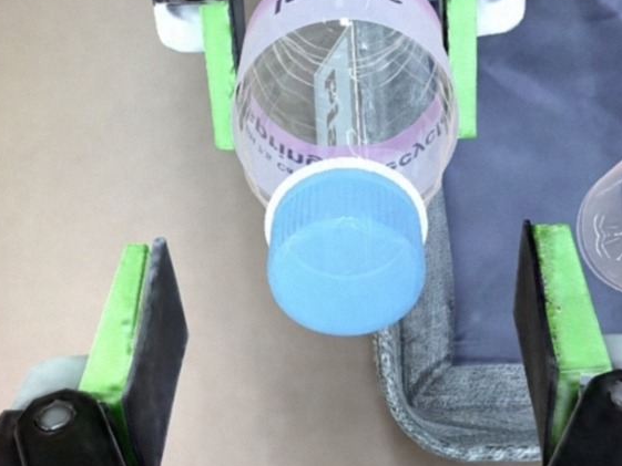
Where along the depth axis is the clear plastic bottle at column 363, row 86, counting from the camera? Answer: Roughly 176 mm.
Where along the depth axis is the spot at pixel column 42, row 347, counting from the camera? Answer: Roughly 496 mm.
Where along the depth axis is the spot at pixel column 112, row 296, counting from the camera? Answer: Roughly 142 mm.
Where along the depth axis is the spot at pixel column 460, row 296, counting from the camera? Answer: Roughly 477 mm.
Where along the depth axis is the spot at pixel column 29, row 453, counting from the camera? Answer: Roughly 114 mm.
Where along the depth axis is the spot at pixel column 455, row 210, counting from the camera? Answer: Roughly 485 mm.
